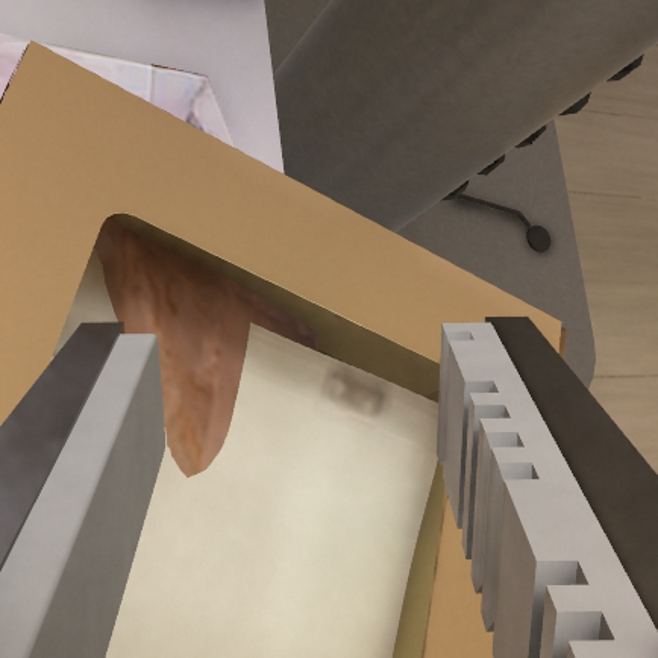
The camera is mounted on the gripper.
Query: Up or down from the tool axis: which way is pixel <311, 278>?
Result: down
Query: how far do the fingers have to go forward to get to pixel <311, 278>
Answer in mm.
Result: 146
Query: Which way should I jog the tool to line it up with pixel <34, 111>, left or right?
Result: left
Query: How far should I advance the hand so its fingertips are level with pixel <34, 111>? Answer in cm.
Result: 13.7
